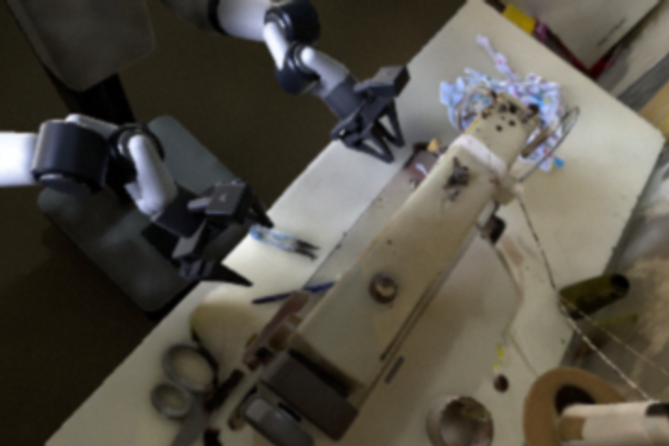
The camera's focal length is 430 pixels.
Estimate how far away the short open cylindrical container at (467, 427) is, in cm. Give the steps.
True span ~ 9.4 cm
Opposite edges: (425, 427), (494, 427)
Apparent span = 494 - 425 = 69 px
Depth = focal length * true span / apparent span = 430 * 9.4 / 69 = 58.6 cm
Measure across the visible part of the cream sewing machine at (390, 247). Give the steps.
True span ~ 17.5 cm
Opposite edges: (355, 224), (443, 283)
Apparent span = sqrt((443 - 355)**2 + (283 - 224)**2) = 106 px
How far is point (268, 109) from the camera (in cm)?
167.2
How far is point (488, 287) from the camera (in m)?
0.714
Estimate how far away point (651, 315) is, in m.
0.642
